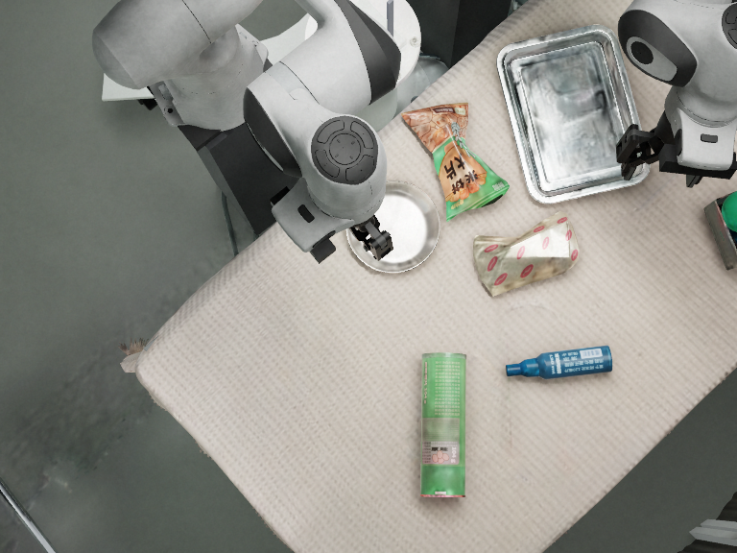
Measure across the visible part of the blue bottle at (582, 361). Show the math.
Physical size ≈ 10.6 cm
Edges: (538, 367), (612, 358)
Apparent size = √((612 − 538)² + (367 − 358)²) = 75 px
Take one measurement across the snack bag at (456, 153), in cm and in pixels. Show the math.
Physical size ≈ 16.9 cm
Edges: (436, 105), (479, 207)
Apparent size = √((479 − 436)² + (207 − 105)²) = 111 px
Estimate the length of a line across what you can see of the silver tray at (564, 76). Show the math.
Physical size ≈ 25.3 cm
Edges: (552, 33), (593, 194)
Apparent size = √((593 − 552)² + (194 − 33)²) = 166 px
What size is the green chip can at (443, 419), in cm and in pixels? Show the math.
Physical size ≈ 19.6 cm
Edges: (442, 497), (444, 357)
Apparent size = √((444 − 442)² + (497 − 357)²) = 140 px
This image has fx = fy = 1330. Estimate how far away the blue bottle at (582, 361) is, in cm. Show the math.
Distance from the camera = focal length × physical size ÷ apparent size = 1330 × 10.6 ÷ 75 = 188.0 cm
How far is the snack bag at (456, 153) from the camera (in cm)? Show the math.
Distance from the camera = focal length × physical size ÷ apparent size = 1330 × 16.9 ÷ 111 = 202.5 cm
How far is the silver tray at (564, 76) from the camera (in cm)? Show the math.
Distance from the camera = focal length × physical size ÷ apparent size = 1330 × 25.3 ÷ 166 = 202.7 cm
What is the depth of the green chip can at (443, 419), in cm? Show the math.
Distance from the camera = focal length × physical size ÷ apparent size = 1330 × 19.6 ÷ 140 = 186.2 cm
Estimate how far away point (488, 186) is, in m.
1.966
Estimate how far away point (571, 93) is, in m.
2.016
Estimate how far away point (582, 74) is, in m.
2.020
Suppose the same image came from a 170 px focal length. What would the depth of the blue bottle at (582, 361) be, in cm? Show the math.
Distance from the camera = focal length × physical size ÷ apparent size = 170 × 10.6 ÷ 75 = 24.0 cm
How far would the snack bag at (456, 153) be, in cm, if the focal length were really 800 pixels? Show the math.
Distance from the camera = focal length × physical size ÷ apparent size = 800 × 16.9 ÷ 111 = 121.8 cm
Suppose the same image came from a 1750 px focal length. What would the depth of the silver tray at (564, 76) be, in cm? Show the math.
Distance from the camera = focal length × physical size ÷ apparent size = 1750 × 25.3 ÷ 166 = 266.7 cm
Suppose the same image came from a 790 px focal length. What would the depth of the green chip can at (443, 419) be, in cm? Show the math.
Distance from the camera = focal length × physical size ÷ apparent size = 790 × 19.6 ÷ 140 = 110.6 cm
